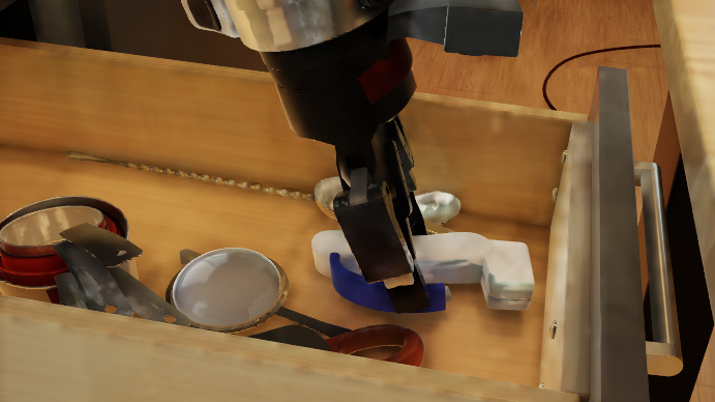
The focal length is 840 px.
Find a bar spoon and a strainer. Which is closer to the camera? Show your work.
Bar spoon: at (97, 160), depth ≈ 64.7 cm
Strainer: at (240, 280), depth ≈ 50.6 cm
Compare the depths: 50.6 < 64.7
Closer: strainer
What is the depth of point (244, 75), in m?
0.588
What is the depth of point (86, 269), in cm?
46.3
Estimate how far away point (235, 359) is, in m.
0.376
